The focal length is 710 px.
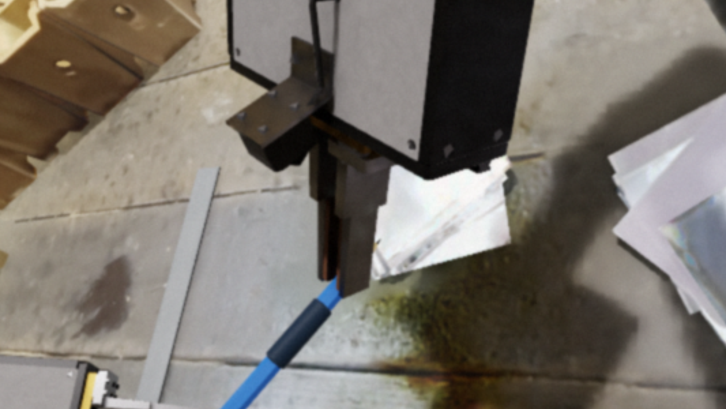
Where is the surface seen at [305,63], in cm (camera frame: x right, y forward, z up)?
(-2.3, 28.7, 5.7)

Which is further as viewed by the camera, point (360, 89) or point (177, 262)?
point (177, 262)

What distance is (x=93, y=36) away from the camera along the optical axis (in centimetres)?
78.1

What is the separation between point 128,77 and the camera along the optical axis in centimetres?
84.7

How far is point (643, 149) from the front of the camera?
18.10 inches

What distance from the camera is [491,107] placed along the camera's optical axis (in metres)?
0.256

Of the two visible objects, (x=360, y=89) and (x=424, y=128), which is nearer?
(x=424, y=128)

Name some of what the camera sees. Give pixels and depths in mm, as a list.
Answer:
- tan box [105, 4]: 755 mm
- long flat bar [176, 284]: 688 mm
- blue pencil [328, 299]: 350 mm

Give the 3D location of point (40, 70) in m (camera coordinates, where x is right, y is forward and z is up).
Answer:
(-0.359, 0.795, 0.149)

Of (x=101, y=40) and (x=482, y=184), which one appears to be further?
(x=101, y=40)

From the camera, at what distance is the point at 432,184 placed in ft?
1.751

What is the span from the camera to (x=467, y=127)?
252mm

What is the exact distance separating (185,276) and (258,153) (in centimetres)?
42.7

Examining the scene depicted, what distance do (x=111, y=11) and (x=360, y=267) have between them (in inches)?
21.81

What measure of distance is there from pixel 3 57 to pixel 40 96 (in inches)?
3.01

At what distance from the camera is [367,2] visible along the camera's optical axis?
0.250m

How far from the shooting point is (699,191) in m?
0.424
